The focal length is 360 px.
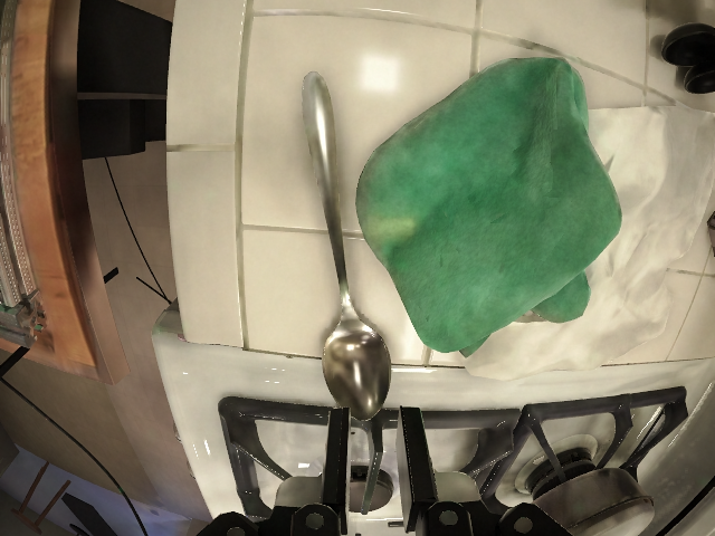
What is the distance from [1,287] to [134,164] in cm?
103.0

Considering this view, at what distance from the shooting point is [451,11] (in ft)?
0.44

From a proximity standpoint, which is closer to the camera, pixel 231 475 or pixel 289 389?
pixel 289 389

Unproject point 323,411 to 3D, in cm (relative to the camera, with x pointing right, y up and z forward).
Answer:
(-2.3, -9.9, 23.0)

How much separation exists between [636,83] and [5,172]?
471mm

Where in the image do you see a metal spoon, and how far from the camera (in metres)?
(348, 343), 0.204 metres

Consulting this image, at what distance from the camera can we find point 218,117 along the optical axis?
0.517 feet

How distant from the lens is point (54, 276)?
0.24 meters

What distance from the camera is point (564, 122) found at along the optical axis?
123 millimetres

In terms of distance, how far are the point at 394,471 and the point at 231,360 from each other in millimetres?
191

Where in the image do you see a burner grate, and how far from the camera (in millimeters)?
(236, 408), 226 millimeters

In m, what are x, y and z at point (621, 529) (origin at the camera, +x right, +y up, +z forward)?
(0.226, -0.224, 0.183)

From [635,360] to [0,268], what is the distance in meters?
0.54

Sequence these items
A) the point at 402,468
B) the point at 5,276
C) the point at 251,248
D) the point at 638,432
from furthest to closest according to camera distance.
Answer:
the point at 638,432
the point at 5,276
the point at 251,248
the point at 402,468

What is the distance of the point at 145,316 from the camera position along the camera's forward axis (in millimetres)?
1285

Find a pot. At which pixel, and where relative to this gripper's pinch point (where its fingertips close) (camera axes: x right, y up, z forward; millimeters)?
(565, 510), offset (172, -152, 101)

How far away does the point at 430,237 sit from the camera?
169 millimetres

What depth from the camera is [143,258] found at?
1.18 m

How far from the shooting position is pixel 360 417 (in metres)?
0.20

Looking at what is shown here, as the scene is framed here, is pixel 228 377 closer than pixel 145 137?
Yes

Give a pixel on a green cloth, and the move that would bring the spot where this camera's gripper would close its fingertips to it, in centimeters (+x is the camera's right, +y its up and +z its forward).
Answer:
[497, 161], offset (6.1, 10.6, 4.2)
